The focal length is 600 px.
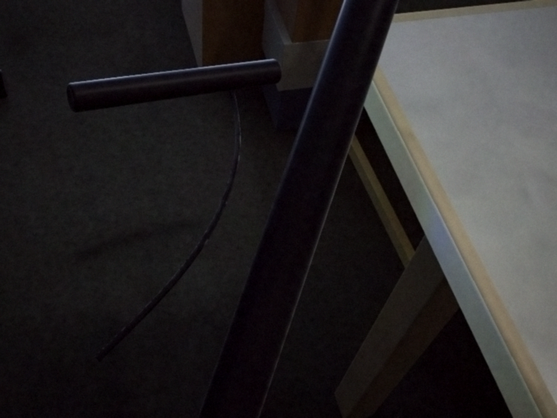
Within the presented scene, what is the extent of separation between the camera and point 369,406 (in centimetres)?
100.6

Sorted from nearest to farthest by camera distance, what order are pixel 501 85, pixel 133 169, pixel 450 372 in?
pixel 501 85, pixel 450 372, pixel 133 169

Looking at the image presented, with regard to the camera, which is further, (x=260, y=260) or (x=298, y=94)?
(x=298, y=94)

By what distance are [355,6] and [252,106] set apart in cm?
124.7

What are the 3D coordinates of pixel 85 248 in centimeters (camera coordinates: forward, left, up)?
(120.3, 38.7, -7.9)

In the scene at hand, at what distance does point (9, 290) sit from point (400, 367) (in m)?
0.740

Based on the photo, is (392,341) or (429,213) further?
(392,341)

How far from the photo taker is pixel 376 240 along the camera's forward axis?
4.224ft

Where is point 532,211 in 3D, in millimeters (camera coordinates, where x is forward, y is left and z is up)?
(404, -171, -2)

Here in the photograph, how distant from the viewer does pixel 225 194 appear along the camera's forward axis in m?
0.433

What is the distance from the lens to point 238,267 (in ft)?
3.987

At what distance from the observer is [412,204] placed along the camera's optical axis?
0.431 meters

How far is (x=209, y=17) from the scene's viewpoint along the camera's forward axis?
1344 mm

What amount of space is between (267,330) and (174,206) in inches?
42.67

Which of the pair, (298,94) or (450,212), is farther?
(298,94)

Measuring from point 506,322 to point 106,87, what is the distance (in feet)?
1.062

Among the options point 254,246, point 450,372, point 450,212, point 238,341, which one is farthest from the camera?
point 254,246

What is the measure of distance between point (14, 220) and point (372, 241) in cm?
74.3

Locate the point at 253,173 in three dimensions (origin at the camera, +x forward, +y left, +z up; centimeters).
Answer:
(135.7, 5.6, 8.1)

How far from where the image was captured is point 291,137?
1430 mm

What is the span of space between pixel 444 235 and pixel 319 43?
91.7 cm

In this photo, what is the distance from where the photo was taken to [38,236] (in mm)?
1208

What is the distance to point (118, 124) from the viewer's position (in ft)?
4.581
